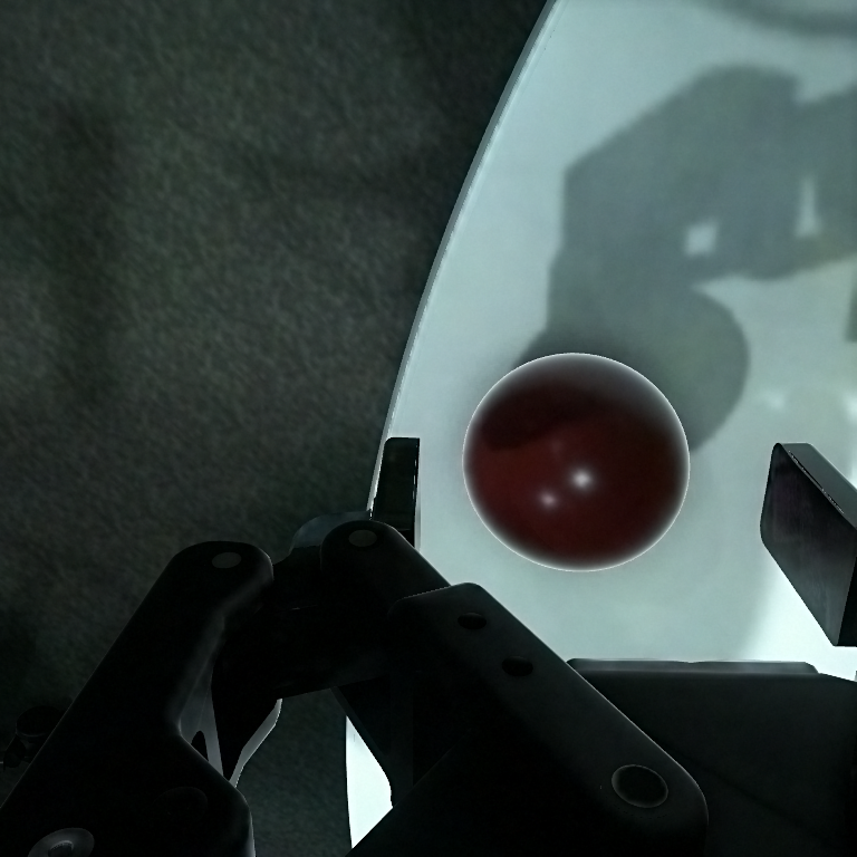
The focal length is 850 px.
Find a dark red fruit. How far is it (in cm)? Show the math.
Pixel: (602, 485)
Edge pixels: (461, 461), (689, 461)
Apparent span = 689 − 461 = 228 px
Physical span ≈ 5.1 cm
Distance = focal length × physical span / apparent span = 850 × 5.1 / 228 = 19.0 cm
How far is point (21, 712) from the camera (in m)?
1.201
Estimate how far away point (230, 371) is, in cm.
100.6
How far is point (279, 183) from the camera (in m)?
0.924
